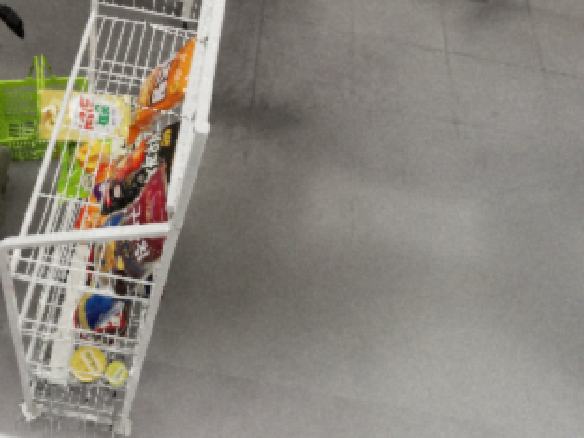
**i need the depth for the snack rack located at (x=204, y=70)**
0.77 meters

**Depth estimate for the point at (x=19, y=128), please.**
2.28 meters

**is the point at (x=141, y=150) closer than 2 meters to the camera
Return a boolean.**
true

